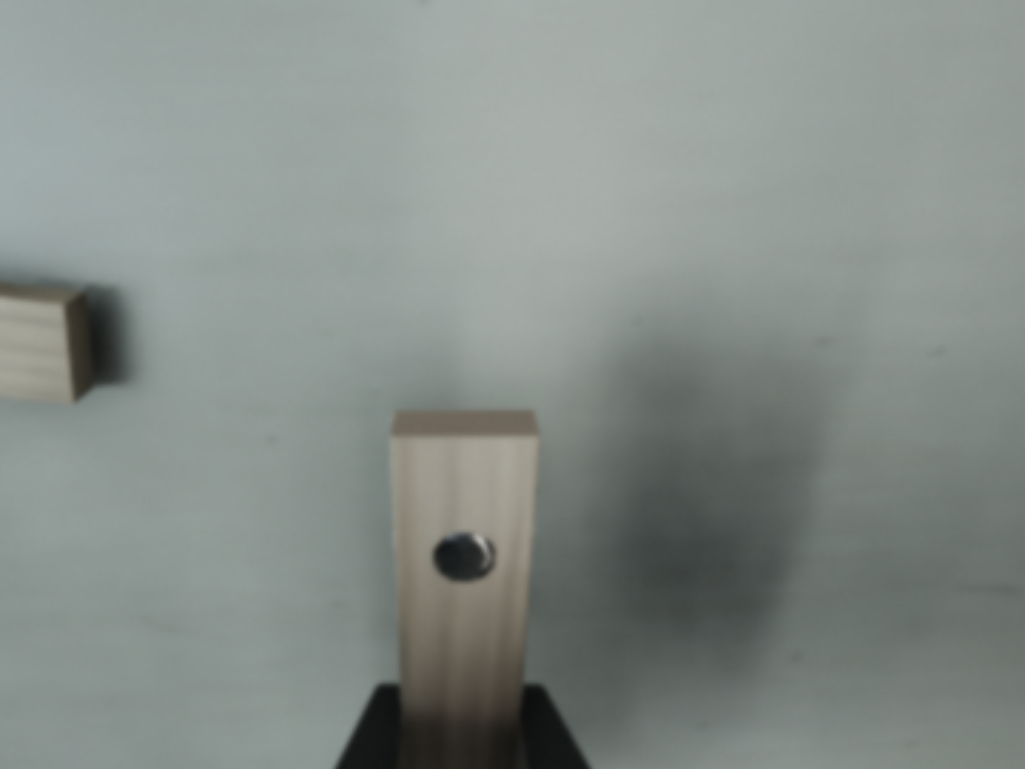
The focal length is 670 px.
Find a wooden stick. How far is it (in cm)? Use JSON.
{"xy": [476, 565], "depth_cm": 8.5}
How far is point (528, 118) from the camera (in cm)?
10.4
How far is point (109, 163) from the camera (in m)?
0.10
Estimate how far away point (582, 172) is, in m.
0.11
